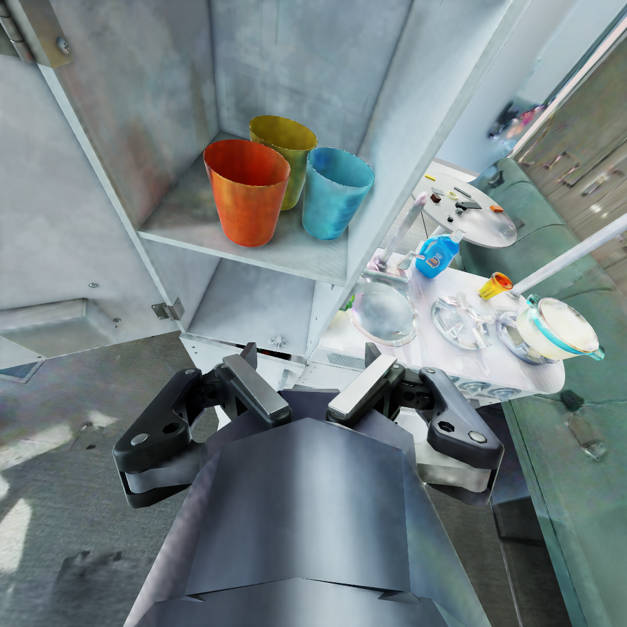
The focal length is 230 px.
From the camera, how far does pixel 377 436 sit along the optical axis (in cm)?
9.0

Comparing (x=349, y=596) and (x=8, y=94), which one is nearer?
(x=349, y=596)

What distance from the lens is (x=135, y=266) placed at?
29.0 centimetres

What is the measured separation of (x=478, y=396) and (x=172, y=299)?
665 millimetres

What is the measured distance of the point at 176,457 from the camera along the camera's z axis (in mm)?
88

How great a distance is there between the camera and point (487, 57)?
0.119 meters

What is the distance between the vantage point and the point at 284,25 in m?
0.290

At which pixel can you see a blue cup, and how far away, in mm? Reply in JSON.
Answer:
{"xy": [329, 218], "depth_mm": 268}

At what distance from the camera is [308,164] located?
0.789 feet

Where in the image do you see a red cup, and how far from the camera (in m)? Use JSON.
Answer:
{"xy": [258, 195], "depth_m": 0.204}

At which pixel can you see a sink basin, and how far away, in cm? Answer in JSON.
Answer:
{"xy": [377, 322], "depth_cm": 53.8}

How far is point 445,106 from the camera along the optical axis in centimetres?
14.2

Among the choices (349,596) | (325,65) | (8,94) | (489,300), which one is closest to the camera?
(349,596)

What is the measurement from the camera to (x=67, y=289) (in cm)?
28.2

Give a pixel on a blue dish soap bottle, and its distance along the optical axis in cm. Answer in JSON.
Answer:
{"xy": [439, 255], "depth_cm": 51.5}

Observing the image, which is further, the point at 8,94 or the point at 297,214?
the point at 297,214

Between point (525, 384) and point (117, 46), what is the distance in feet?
2.426

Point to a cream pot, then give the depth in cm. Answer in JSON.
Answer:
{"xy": [558, 336], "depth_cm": 43.7}

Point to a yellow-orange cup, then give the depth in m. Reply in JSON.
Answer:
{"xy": [485, 291], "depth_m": 0.561}

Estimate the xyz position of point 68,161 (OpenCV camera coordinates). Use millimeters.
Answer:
(-198, -122, 185)

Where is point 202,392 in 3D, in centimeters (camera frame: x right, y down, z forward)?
(-6.2, 4.5, 12.9)

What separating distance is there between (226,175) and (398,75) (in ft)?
0.732

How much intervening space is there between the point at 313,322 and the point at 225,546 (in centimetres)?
42.9
